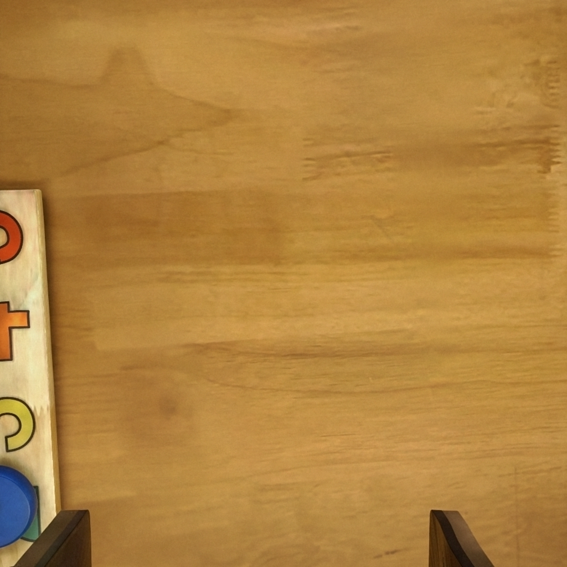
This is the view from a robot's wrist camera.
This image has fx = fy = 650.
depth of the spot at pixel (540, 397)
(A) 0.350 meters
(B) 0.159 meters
A

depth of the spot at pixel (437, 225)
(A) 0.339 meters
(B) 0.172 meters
A

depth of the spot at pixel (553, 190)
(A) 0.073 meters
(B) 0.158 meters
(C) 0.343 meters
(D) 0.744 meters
C

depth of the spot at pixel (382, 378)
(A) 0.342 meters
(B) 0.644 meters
A

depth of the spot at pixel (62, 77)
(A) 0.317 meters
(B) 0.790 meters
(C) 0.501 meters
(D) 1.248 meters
A

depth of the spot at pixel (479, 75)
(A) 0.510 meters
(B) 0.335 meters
B

